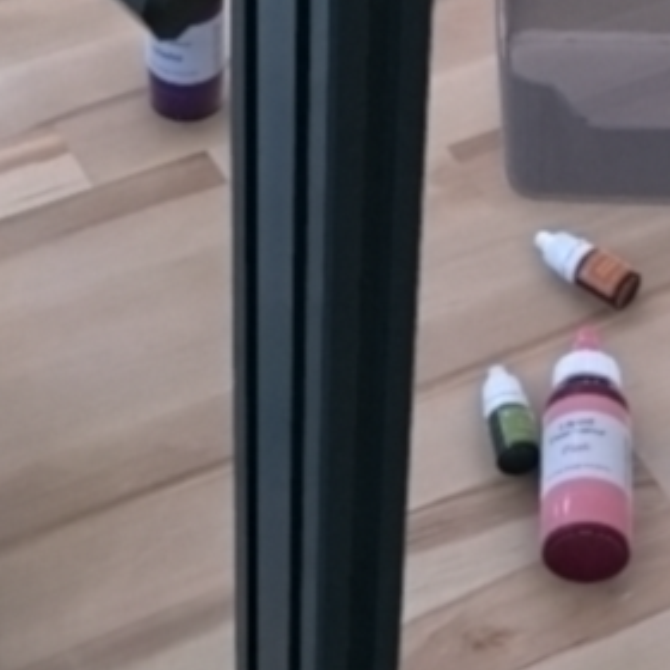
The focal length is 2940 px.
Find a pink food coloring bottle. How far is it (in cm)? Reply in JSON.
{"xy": [601, 501], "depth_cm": 113.4}
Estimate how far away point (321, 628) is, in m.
0.58
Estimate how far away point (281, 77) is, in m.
0.51
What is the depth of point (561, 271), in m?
1.26
